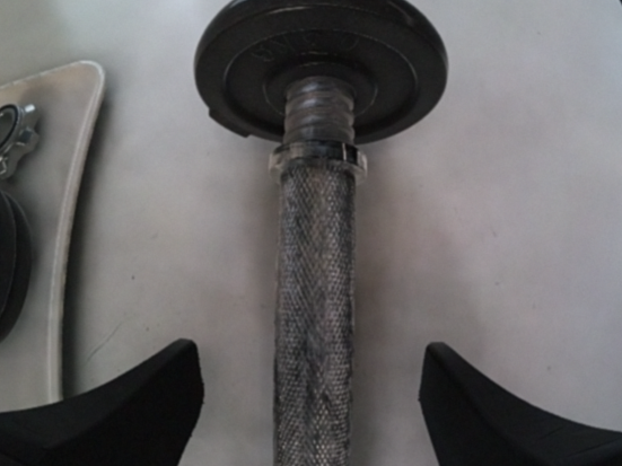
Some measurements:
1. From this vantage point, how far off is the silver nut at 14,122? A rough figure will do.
The silver nut at 14,122 sits about 15 centimetres away.
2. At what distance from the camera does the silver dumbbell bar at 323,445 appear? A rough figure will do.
Roughly 9 centimetres.
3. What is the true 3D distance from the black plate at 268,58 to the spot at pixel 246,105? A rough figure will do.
I get 3 centimetres.
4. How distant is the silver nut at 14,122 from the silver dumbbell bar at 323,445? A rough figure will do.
That's roughly 23 centimetres.
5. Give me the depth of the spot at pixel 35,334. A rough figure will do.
The camera is 14 centimetres from the spot at pixel 35,334.
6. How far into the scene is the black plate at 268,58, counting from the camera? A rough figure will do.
Around 11 centimetres.
